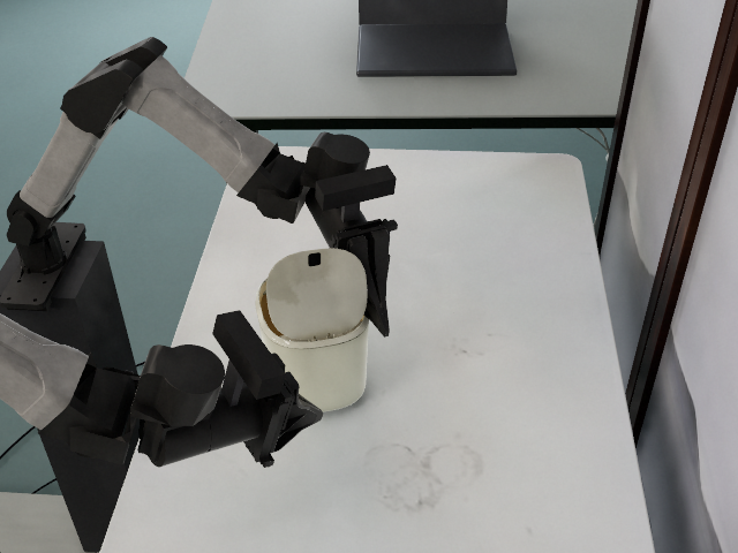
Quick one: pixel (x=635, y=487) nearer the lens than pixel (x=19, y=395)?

Nope.

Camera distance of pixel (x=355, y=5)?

207.1cm.

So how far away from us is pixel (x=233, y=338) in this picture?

82.7cm.

